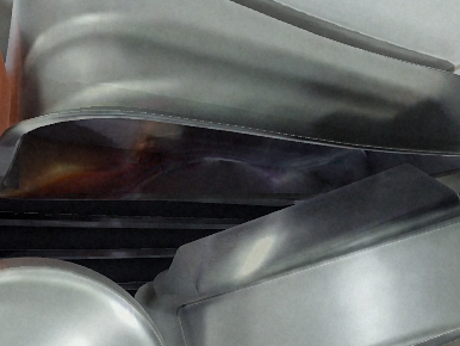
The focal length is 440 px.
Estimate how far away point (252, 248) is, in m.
0.249
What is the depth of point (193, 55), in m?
0.174
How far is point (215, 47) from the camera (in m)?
0.182
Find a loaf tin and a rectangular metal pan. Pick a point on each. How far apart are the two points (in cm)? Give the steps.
Loaf tin: pixel (247, 245), depth ~ 25.2 cm
Rectangular metal pan: pixel (439, 292), depth ~ 23.5 cm
Offset across the image ~ 10.5 cm
Depth offset = 25.2 - 23.5 = 1.7 cm
Distance = sqrt(offset across the image**2 + depth offset**2) = sqrt(10.5**2 + 1.7**2) = 10.6 cm
